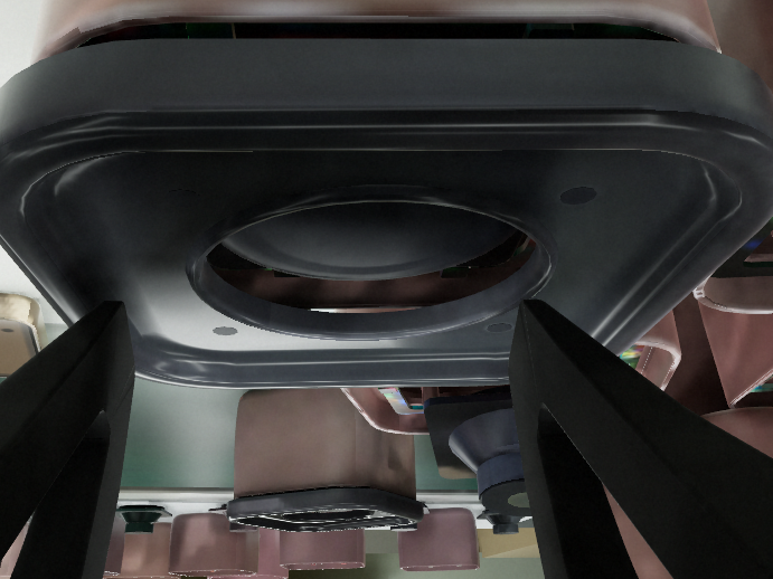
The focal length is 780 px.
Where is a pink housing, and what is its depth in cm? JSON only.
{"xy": [437, 542], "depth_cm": 81.6}
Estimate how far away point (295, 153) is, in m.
0.08
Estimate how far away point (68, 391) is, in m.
0.08
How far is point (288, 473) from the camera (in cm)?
39.0
